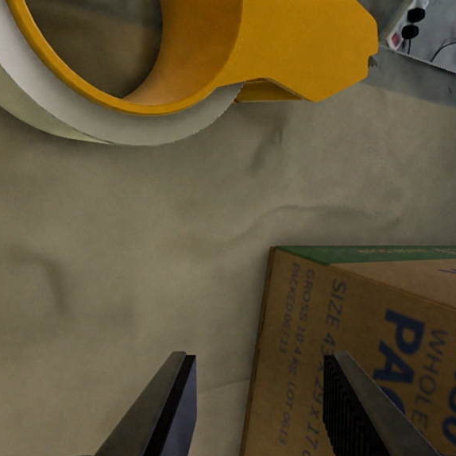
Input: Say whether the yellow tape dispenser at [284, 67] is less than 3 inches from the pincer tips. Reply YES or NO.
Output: NO
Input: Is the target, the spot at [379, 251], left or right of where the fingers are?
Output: right
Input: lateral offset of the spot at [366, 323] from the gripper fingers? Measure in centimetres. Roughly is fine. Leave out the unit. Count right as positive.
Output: 5
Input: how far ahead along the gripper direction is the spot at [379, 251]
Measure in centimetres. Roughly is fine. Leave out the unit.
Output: 16
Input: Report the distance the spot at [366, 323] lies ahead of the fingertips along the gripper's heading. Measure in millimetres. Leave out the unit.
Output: 72
